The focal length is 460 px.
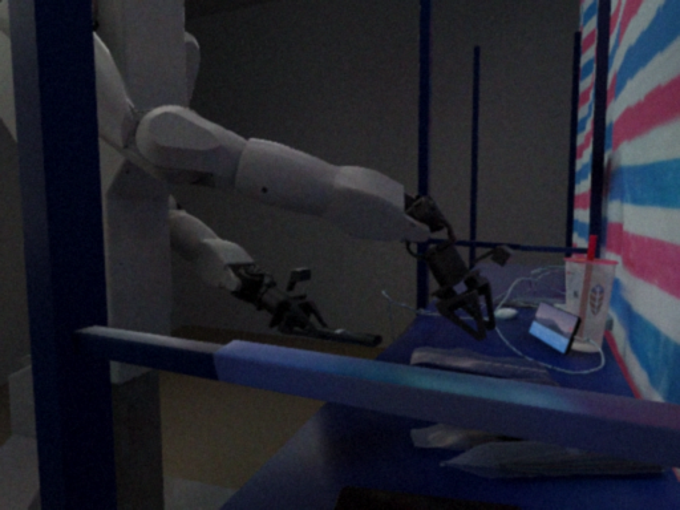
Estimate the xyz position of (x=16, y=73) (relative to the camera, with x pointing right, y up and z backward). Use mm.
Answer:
(-223, 125, -318)

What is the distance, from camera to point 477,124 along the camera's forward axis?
7.822ft

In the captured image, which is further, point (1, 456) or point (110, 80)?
point (1, 456)

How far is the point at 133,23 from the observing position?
882 mm

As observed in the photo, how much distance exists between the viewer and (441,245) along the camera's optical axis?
0.763 m

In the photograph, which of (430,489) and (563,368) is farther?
(563,368)

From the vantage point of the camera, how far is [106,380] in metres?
0.365

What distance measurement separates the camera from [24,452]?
3.538 ft

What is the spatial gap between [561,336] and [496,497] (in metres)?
0.527

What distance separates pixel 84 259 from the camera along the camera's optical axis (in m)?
0.343

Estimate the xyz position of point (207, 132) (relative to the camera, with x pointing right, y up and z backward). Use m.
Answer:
(-0.205, 0.191, -0.718)

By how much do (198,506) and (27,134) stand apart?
1.172 meters

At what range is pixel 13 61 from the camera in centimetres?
31.8

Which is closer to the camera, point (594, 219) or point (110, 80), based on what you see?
point (110, 80)

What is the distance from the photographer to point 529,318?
1152 millimetres

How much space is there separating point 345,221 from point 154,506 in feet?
2.781

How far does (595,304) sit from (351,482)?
0.621 meters

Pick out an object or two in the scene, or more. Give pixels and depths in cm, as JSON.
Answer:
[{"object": "dark cylinder", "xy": [369, 341], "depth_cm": 89.4}, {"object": "clear plastic sleeve", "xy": [478, 361], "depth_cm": 75.8}, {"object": "cup", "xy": [586, 300], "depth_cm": 85.3}]
